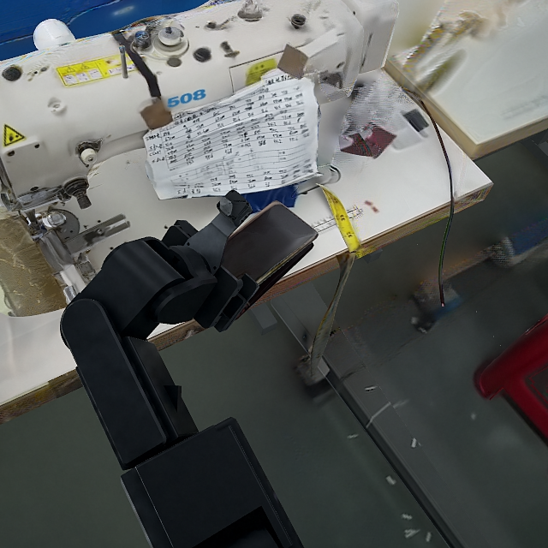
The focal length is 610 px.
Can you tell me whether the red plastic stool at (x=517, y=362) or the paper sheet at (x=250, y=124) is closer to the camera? The paper sheet
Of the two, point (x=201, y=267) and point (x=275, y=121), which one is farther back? Point (x=275, y=121)
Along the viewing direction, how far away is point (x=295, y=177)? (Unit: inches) Roughly 31.1 in
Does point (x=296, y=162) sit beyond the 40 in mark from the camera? No
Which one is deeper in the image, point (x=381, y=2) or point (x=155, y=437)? Point (x=381, y=2)
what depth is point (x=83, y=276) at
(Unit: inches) Roughly 29.7 in
